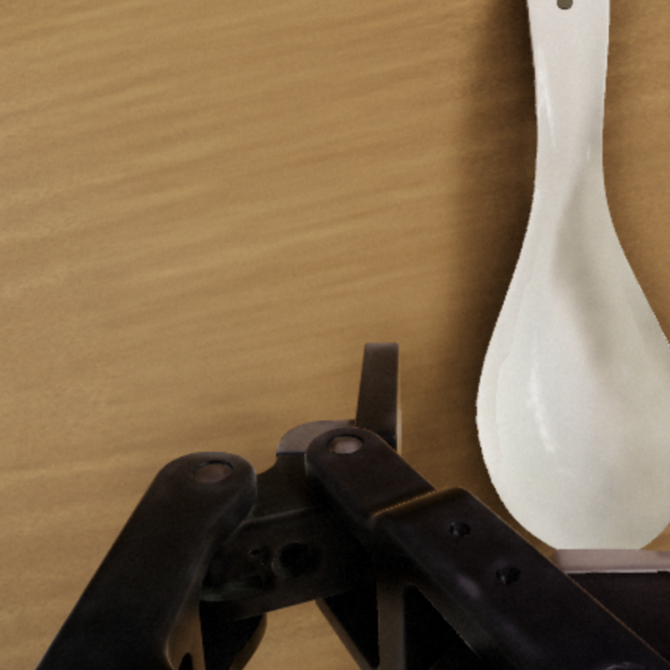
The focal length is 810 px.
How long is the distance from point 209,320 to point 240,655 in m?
0.091

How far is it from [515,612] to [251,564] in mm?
47

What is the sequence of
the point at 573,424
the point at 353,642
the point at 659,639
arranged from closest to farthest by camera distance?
the point at 659,639
the point at 353,642
the point at 573,424

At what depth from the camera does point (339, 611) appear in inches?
4.86

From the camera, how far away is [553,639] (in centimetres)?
7.9

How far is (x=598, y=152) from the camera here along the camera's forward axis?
0.551ft

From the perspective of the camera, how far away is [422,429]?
19.0cm

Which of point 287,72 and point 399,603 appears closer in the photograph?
point 399,603

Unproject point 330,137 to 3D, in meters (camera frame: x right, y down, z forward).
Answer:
(-0.001, -0.047, 0.189)

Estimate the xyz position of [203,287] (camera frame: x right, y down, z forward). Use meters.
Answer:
(-0.031, -0.012, 0.195)

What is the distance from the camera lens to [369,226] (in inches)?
7.45

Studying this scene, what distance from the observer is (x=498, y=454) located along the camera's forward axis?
0.169 metres

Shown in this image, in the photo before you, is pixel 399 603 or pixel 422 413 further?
pixel 422 413

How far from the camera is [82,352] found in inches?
7.83

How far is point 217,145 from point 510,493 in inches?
4.09

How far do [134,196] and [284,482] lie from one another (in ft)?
0.325

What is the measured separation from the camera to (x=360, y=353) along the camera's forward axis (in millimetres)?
191
